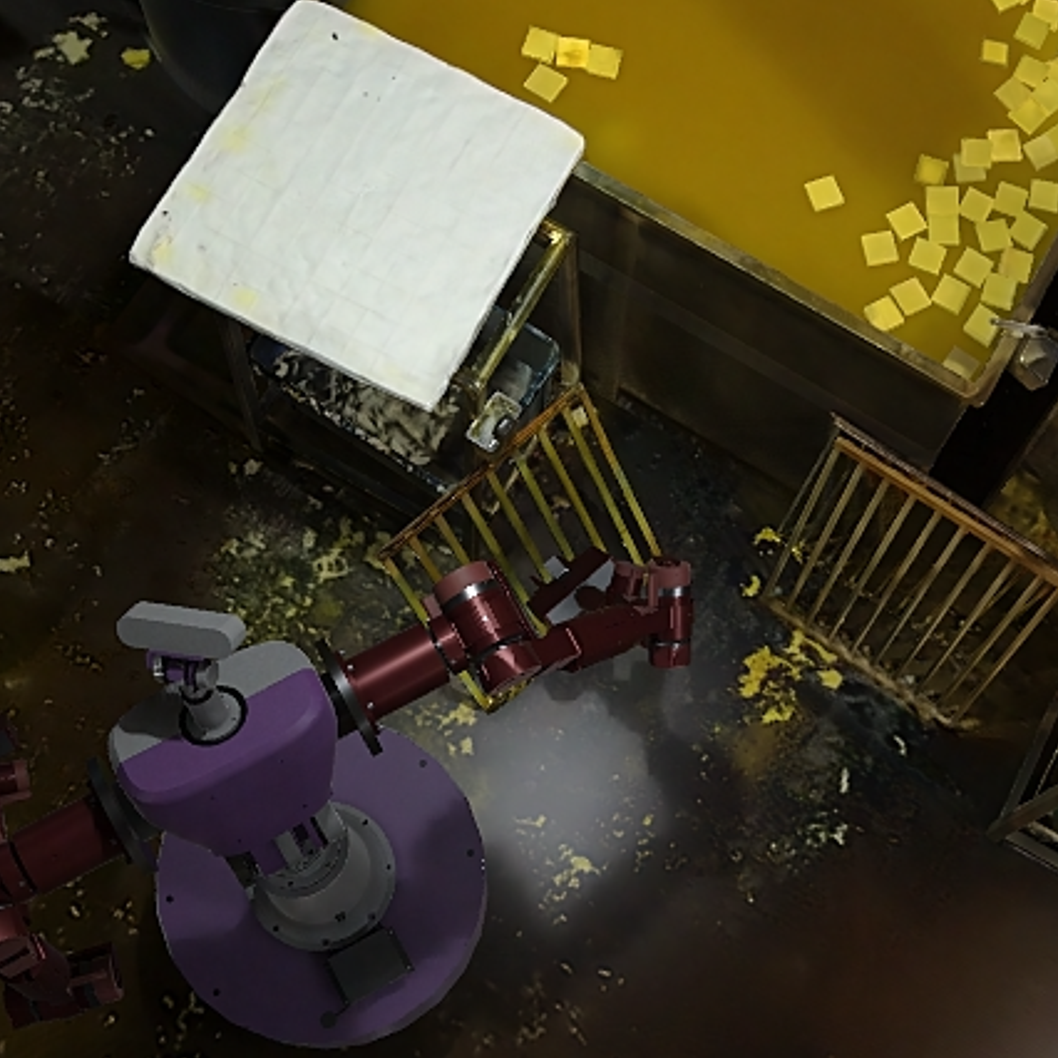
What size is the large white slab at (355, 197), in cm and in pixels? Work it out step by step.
True size ≈ 52.0 cm
Endpoints: (211, 124), (508, 276)
Size in pixels = √((508 - 211)² + (276 - 124)²) = 334 px
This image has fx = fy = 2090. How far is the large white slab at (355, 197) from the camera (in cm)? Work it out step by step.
Depth = focal length × true size / size in pixels = 2090 × 52.0 / 334 = 325.4 cm
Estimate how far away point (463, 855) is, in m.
3.624
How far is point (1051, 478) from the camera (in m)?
3.761
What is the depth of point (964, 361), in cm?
340.9
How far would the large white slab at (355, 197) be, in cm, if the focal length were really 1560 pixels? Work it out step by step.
Depth = focal length × true size / size in pixels = 1560 × 52.0 / 334 = 242.9 cm
